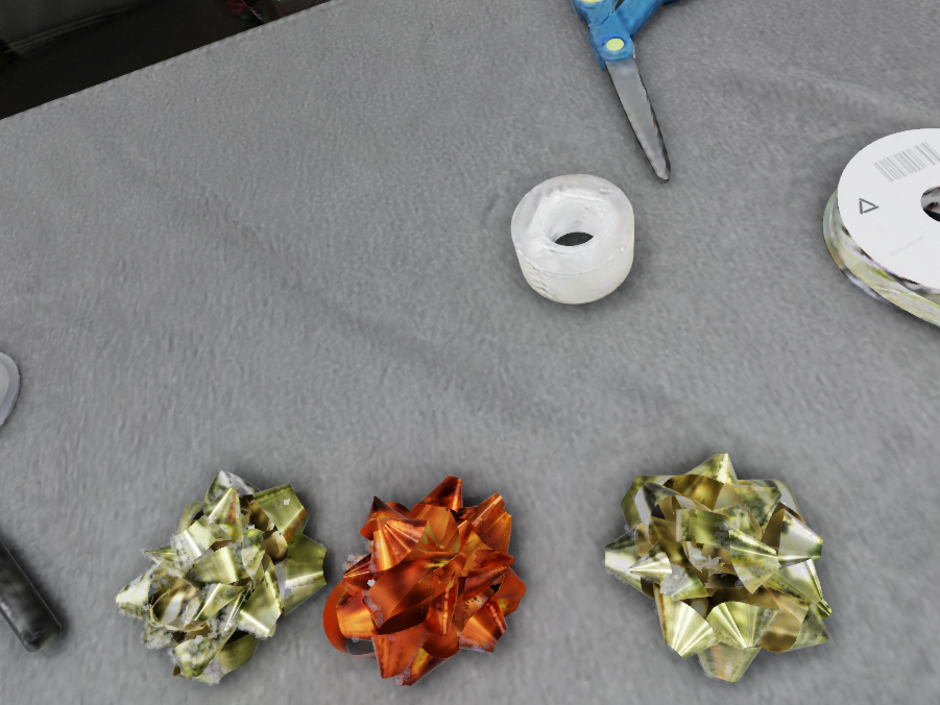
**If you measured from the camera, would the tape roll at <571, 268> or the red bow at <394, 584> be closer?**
That would be the red bow.

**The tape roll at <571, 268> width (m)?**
About 0.05 metres.

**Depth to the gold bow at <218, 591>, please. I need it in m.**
0.20 metres or so.

